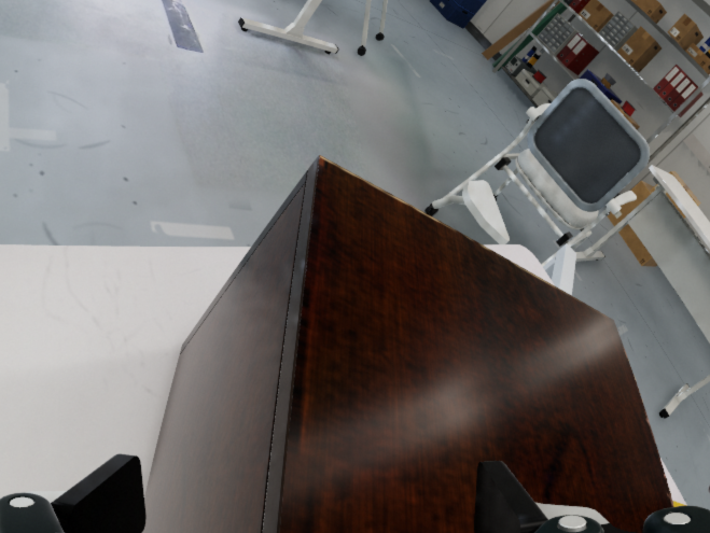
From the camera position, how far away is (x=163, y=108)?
174.6 cm

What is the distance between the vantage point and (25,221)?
46.18 inches

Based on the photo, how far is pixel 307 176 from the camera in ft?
0.912

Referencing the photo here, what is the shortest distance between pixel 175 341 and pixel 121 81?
5.330ft

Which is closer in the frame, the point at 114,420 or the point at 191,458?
the point at 191,458

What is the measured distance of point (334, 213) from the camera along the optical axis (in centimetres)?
25.3

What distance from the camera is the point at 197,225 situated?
5.008 ft

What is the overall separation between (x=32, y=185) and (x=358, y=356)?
1363 millimetres

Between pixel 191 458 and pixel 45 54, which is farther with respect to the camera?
pixel 45 54

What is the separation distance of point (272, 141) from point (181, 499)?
1878mm

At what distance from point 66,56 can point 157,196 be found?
0.681m

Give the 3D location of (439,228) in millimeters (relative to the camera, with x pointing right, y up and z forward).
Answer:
(47, 21, 302)

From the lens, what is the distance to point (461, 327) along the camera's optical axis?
10.06 inches

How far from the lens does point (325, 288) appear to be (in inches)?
8.59

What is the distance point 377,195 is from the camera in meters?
0.285

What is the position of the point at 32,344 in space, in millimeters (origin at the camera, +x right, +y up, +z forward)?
(-220, -58, 324)

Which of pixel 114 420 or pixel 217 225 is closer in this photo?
pixel 114 420
